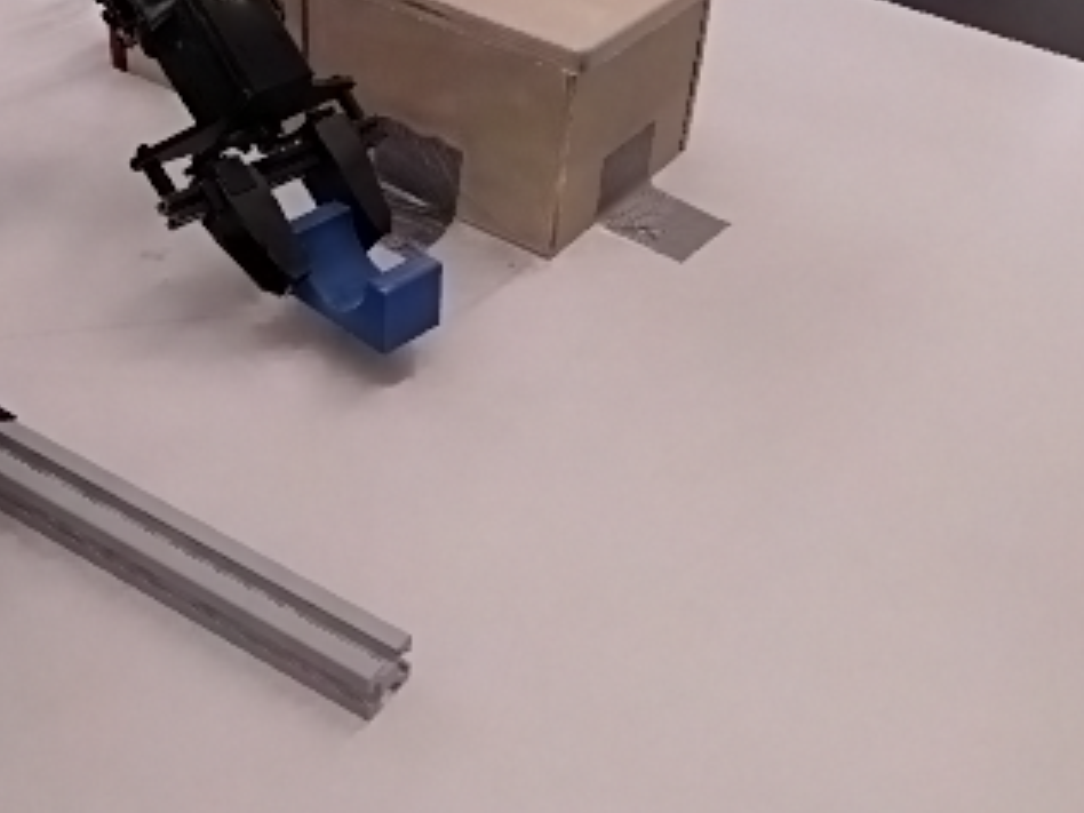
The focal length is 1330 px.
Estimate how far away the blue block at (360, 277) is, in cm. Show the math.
Real size ≈ 6.0 cm
Endpoints: (302, 242), (438, 324)
Apparent size = √((438 - 302)² + (324 - 242)²) = 159 px
Distance = focal length · real size / apparent size = 1330 · 6.0 / 159 = 50.2 cm
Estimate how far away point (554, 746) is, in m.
0.390
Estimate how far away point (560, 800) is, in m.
0.376
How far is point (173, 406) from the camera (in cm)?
48.4
